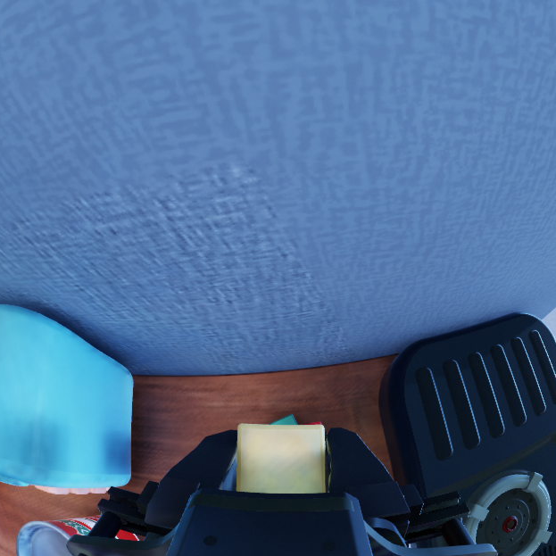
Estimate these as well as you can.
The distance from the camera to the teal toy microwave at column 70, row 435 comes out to 0.14m.
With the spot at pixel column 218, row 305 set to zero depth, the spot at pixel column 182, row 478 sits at -0.09m.
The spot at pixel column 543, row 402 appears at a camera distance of 0.18m.
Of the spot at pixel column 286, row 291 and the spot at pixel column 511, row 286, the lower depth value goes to the spot at pixel column 286, row 291.
